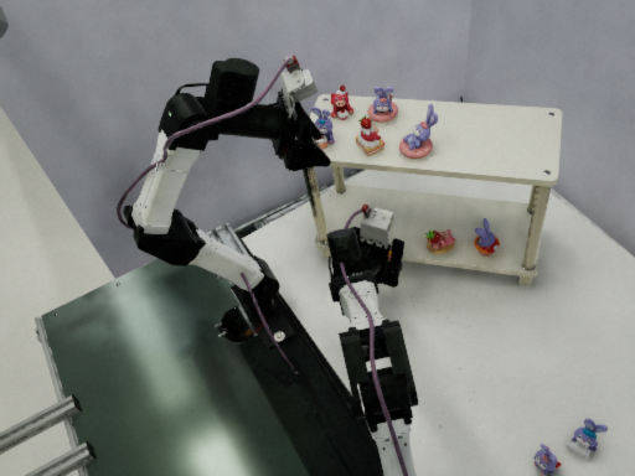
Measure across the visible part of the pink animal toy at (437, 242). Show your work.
Real size ≈ 6.5 cm
Edges: (426, 243), (454, 241)
Size in the image = √((454 − 426)² + (243 − 241)²) = 28 px
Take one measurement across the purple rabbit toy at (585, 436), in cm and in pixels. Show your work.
Real size ≈ 4.4 cm
Edges: (575, 430), (597, 443)
Size in the image = √((597 − 575)² + (443 − 430)²) = 26 px
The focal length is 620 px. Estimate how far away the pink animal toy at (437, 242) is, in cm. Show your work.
Depth = focal length × real size / size in the image = 620 × 6.5 / 28 = 143.9 cm
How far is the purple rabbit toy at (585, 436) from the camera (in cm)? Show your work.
Depth = focal length × real size / size in the image = 620 × 4.4 / 26 = 104.9 cm
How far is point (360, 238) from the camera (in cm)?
125.5
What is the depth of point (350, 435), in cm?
122.1
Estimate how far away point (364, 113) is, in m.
1.29
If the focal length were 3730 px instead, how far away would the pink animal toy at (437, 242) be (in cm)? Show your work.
Depth = focal length × real size / size in the image = 3730 × 6.5 / 28 = 865.9 cm
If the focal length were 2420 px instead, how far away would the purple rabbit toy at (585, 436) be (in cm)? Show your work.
Depth = focal length × real size / size in the image = 2420 × 4.4 / 26 = 409.5 cm
